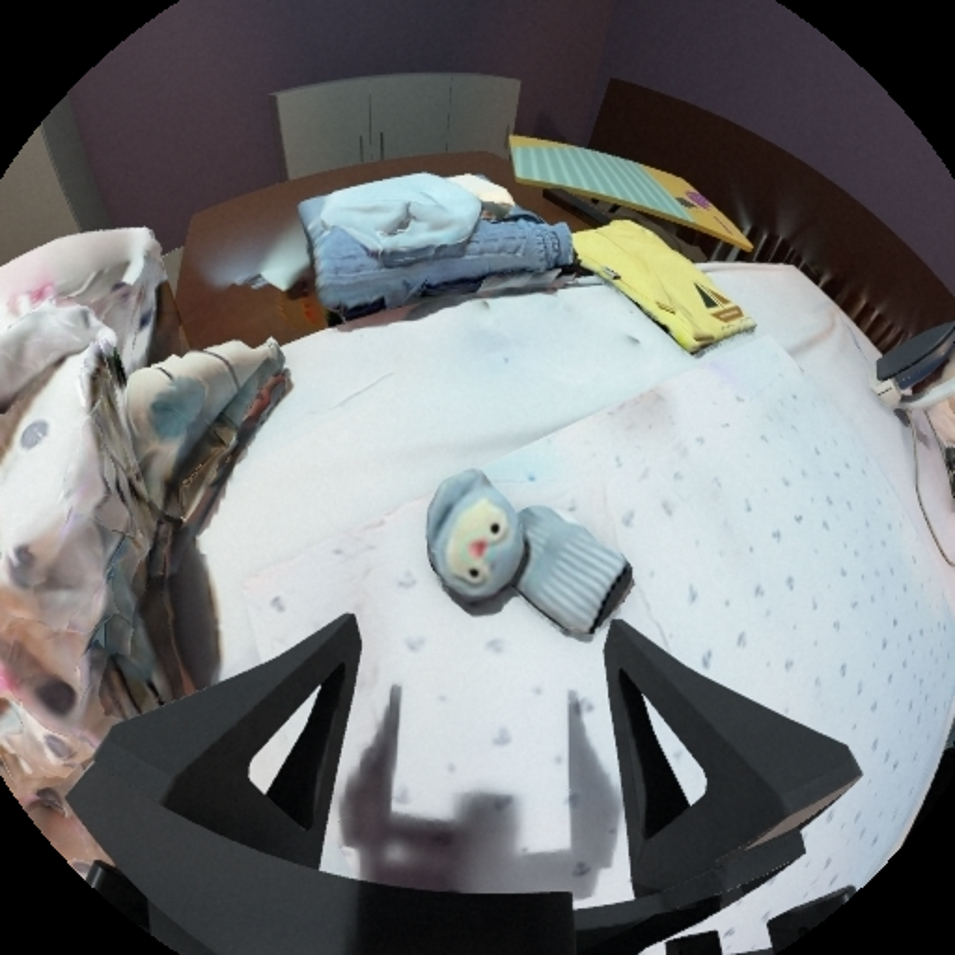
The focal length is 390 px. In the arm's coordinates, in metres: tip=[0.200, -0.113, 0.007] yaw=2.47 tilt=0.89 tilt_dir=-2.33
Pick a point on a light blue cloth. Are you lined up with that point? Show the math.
Light blue cloth: at (390, 204)
Going straight down, the gripper lands at: (466, 649)
Offset right in the picture ≈ -0.071 m
Offset up in the picture ≈ 0.267 m
Picture right, in the arm's axes = (cos(yaw), sin(yaw)) = (cos(2.47), sin(2.47)) = (-0.783, 0.622)
Picture up, in the arm's axes = (-sin(yaw), cos(yaw)) = (-0.622, -0.783)
Move = offset right × picture right + offset up × picture up = -0.071 × (-0.783, 0.622) + 0.267 × (-0.622, -0.783) = (-0.110, -0.253) m
Goal = tip + move = (0.200, -0.113) + (-0.110, -0.253) = (0.090, -0.366) m
Distance to move = √((-0.110)² + (-0.253)²) = 0.276 m
Lined up (within 0.02 m)? 0.276 ≥ 0.02, so no
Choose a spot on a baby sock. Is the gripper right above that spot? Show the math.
Baby sock: at (476, 536)
Going straight down, the gripper lands at: (466, 649)
Offset right in the picture ≈ 0.000 m
Offset up in the picture ≈ 0.046 m
Picture right, in the arm's axes = (cos(yaw), sin(yaw)) = (cos(2.47), sin(2.47)) = (-0.783, 0.622)
Picture up, in the arm's axes = (-sin(yaw), cos(yaw)) = (-0.622, -0.783)
Move = offset right × picture right + offset up × picture up = 0.000 × (-0.783, 0.622) + 0.046 × (-0.622, -0.783) = (-0.029, -0.036) m
Goal = tip + move = (0.200, -0.113) + (-0.029, -0.036) = (0.171, -0.149) m
Distance to move = √((-0.029)² + (-0.036)²) = 0.046 m
Lined up (within 0.02 m)? 0.046 ≥ 0.02, so no
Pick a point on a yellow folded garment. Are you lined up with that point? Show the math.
Yellow folded garment: at (696, 308)
Going straight down, the gripper lands at: (466, 649)
Offset right in the picture ≈ 0.213 m
Offset up in the picture ≈ 0.292 m
Picture right, in the arm's axes = (cos(yaw), sin(yaw)) = (cos(2.47), sin(2.47)) = (-0.783, 0.622)
Picture up, in the arm's axes = (-sin(yaw), cos(yaw)) = (-0.622, -0.783)
Move = offset right × picture right + offset up × picture up = 0.213 × (-0.783, 0.622) + 0.292 × (-0.622, -0.783) = (-0.348, -0.096) m
Goal = tip + move = (0.200, -0.113) + (-0.348, -0.096) = (-0.148, -0.209) m
Distance to move = √((-0.348)² + (-0.096)²) = 0.361 m
Lined up (within 0.02 m)? 0.361 ≥ 0.02, so no
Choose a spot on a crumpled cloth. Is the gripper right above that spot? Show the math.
Crumpled cloth: at (230, 396)
Going straight down, the gripper lands at: (466, 649)
Offset right in the picture ≈ -0.148 m
Offset up in the picture ≈ 0.121 m
Picture right, in the arm's axes = (cos(yaw), sin(yaw)) = (cos(2.47), sin(2.47)) = (-0.783, 0.622)
Picture up, in the arm's axes = (-sin(yaw), cos(yaw)) = (-0.622, -0.783)
Move = offset right × picture right + offset up × picture up = -0.148 × (-0.783, 0.622) + 0.121 × (-0.622, -0.783) = (0.041, -0.187) m
Goal = tip + move = (0.200, -0.113) + (0.041, -0.187) = (0.241, -0.300) m
Distance to move = √(0.041² + (-0.187)²) = 0.191 m
Lined up (within 0.02 m)? 0.191 ≥ 0.02, so no
